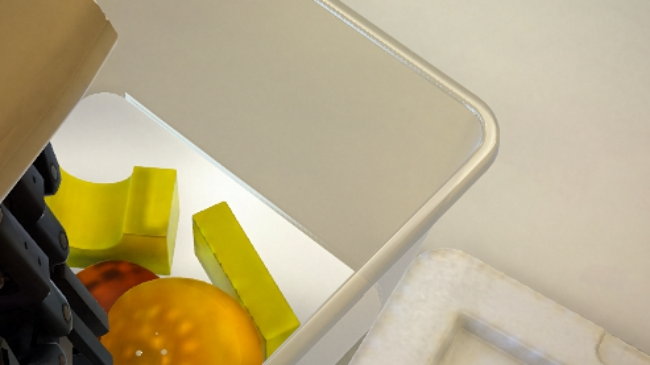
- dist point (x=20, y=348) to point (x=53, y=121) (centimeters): 15.5
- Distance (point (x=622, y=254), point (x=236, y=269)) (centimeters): 14.9
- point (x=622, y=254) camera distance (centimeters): 81.6
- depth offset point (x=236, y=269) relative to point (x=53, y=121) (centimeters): 35.4
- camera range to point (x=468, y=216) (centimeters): 82.4
